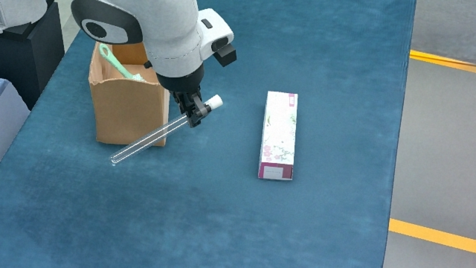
### How wide is the white long carton located at (281, 139) where the fingers would close on it?
Looks like 0.06 m.

### Let me know the depth of the white long carton located at (281, 139).
That's 1.50 m.

### The clear tube located at (117, 155) or the light green brush located at (124, 74), farther from camera?
The light green brush is the more distant one.

